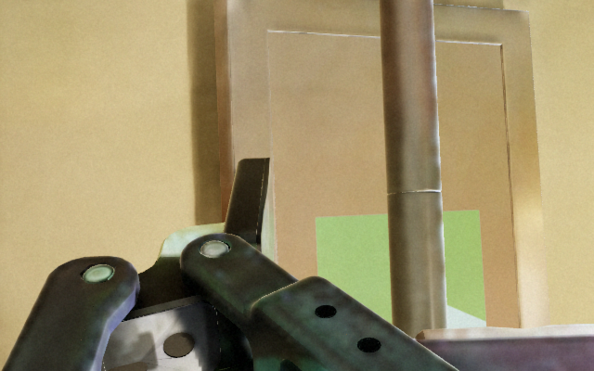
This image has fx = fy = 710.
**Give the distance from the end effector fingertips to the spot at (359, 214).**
255 mm in a straight line.

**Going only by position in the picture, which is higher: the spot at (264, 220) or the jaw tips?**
In the picture, the jaw tips appear higher than the spot at (264, 220).

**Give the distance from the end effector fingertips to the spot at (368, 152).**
260 mm in a straight line.

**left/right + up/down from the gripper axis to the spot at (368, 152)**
The in-plane displacement from the gripper axis to the spot at (368, 152) amounts to 13 mm to the right and 100 mm down.

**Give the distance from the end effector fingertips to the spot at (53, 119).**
271 mm in a straight line.

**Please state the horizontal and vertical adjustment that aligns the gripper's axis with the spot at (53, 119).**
You'd move 164 mm to the left and 66 mm down.

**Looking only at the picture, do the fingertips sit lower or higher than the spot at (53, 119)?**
In the picture, the fingertips appear lower than the spot at (53, 119).

